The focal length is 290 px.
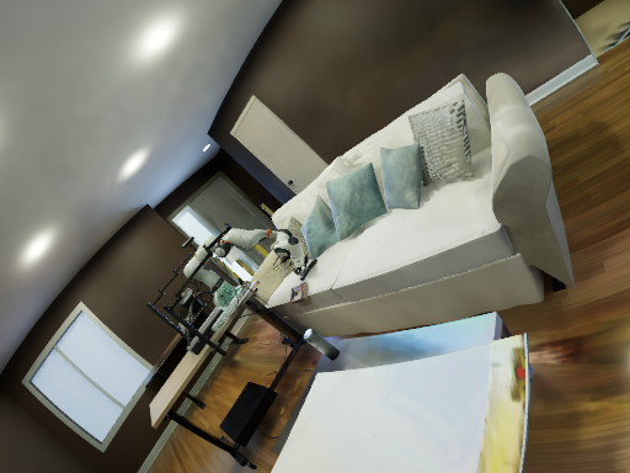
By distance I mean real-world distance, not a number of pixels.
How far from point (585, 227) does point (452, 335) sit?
3.035ft

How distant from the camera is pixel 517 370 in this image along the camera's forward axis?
484mm

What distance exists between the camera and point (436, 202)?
125.6 centimetres

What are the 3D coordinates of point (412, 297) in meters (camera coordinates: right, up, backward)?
(0.462, -0.288, -1.286)

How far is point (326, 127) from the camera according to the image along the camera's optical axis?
126.43 inches

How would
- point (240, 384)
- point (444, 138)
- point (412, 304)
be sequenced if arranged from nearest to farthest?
point (444, 138)
point (412, 304)
point (240, 384)

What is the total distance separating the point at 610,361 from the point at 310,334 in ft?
3.715

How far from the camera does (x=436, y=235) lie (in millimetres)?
1059

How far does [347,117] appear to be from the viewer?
3009 millimetres

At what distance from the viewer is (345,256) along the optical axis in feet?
5.675

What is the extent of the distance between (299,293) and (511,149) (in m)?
1.421

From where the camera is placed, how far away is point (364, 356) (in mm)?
993

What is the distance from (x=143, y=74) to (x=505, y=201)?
7.808ft

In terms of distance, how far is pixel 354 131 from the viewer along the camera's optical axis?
308.9cm

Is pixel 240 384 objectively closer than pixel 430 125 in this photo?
No

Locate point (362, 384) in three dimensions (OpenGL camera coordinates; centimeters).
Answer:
(15.7, -49.2, -86.1)

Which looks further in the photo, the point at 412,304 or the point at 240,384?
the point at 240,384
